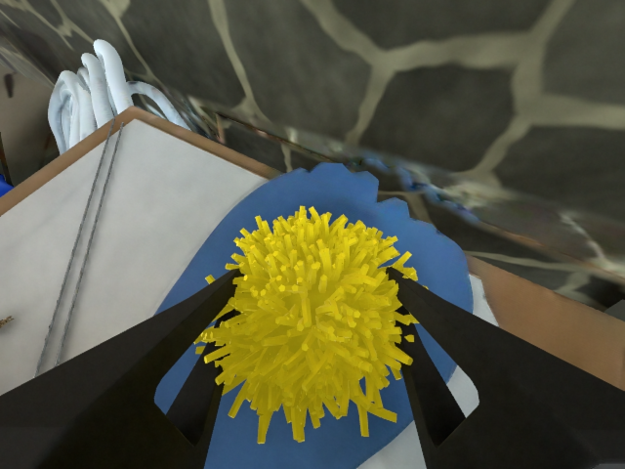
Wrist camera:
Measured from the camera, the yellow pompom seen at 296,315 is eighty-seven millimetres away.
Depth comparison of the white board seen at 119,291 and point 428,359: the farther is the white board seen at 119,291.
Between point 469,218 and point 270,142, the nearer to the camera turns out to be point 469,218.
